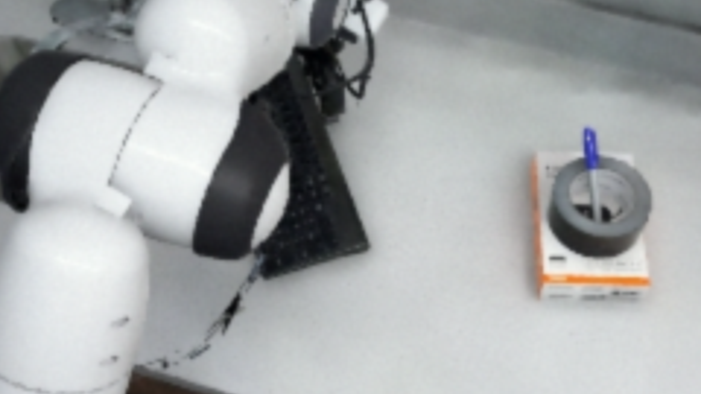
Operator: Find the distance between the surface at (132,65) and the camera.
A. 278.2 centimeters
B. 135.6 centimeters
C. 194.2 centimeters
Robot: B
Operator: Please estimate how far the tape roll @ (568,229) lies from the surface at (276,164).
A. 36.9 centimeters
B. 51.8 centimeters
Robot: B
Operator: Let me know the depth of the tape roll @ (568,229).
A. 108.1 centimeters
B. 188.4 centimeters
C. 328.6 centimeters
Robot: A
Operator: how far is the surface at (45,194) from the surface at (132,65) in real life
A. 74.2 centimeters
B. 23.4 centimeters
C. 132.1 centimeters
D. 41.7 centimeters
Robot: A
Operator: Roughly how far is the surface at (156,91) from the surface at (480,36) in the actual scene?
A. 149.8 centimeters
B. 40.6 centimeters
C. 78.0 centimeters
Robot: C
